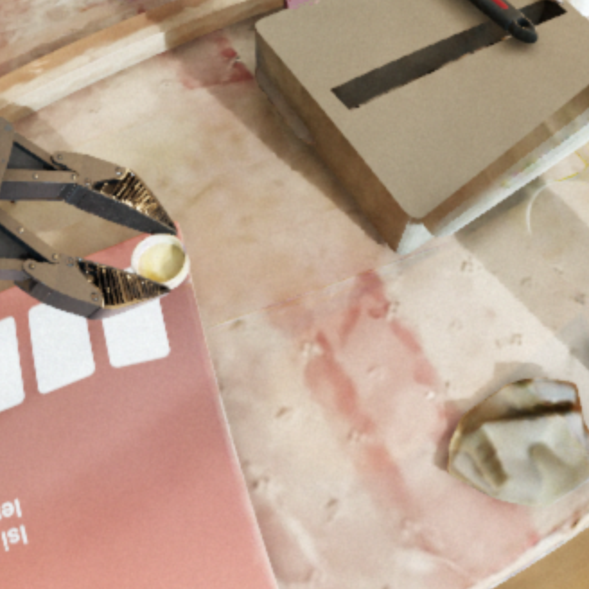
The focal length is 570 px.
- Please tell me the depth of the red catalog book at <131, 471> as seen from the camera.
- Approximately 0.355 m
- The spot at <146, 61> nearer to the lens than the round cap at <169, 252>? Answer yes or no.
- No
- Depth of the spot at <482, 76> from the viewer?
- Approximately 0.448 m
- the camera and the spot at <140, 440> more than 0.53 m apart? Answer yes or no.
- No
- In the actual world, the spot at <263, 557> is how far from the round cap at <169, 252>?
- Approximately 0.209 m
- Taking 0.2 m as the threshold, is the spot at <263, 557> beyond it from the camera? Answer yes or no.
- Yes
- What's the camera's distance to the spot at <541, 304>?
- Approximately 0.436 m
